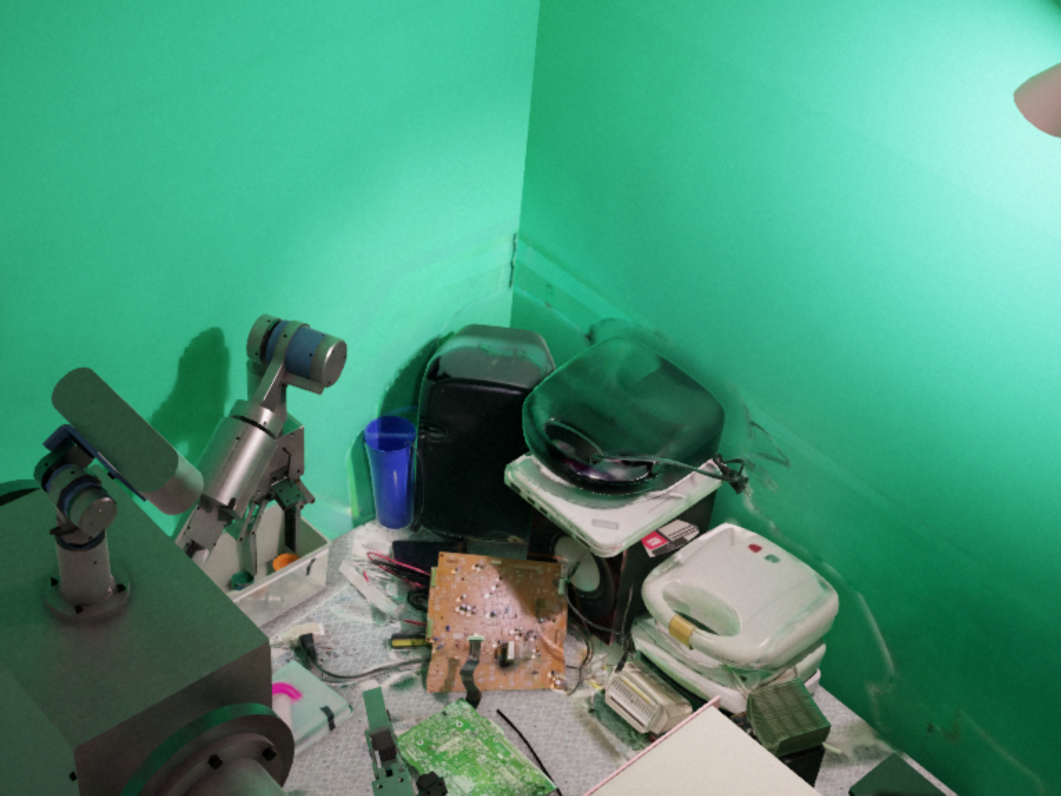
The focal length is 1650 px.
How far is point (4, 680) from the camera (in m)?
1.32
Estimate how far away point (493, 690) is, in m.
2.13
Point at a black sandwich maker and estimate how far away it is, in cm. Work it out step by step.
Position in the image: (614, 384)
Endpoints: (522, 413), (725, 417)
Size in the image = √((725 − 522)² + (417 − 413)²) = 203 px
Real size ≈ 25.5 cm
Depth = focal length × real size ÷ size in the image = 1650 × 25.5 ÷ 203 = 207.3 cm
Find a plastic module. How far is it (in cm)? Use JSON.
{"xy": [645, 712], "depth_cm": 205.7}
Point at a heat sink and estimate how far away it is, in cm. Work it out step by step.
Position in the image: (784, 724)
Endpoints: (778, 684), (797, 751)
Size in the image = √((797 − 778)² + (751 − 684)²) = 70 px
Real size ≈ 8.1 cm
Depth = focal length × real size ÷ size in the image = 1650 × 8.1 ÷ 70 = 190.9 cm
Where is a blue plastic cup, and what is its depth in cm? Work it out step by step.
Position in the image: (395, 445)
Endpoints: (387, 416), (404, 527)
Size in the image = √((404 − 387)² + (527 − 416)²) = 112 px
Real size ≈ 16.5 cm
Depth = focal length × real size ÷ size in the image = 1650 × 16.5 ÷ 112 = 243.1 cm
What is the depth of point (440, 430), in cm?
222.6
